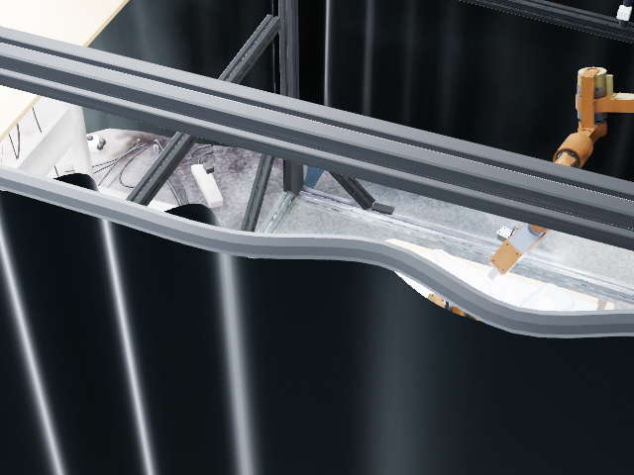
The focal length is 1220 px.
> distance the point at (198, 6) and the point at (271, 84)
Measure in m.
The estimated distance from the point at (271, 84) to the point at (198, 6) is 0.37 metres.
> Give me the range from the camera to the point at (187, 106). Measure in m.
The depth of the point at (187, 106) is 1.20 metres.
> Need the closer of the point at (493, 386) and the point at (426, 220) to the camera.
Of the point at (493, 386) and the point at (426, 220), the lower depth value goes to the point at (493, 386).
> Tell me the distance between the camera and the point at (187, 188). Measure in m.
Seen from the camera, the point at (187, 188) lies at a depth of 4.14 metres.
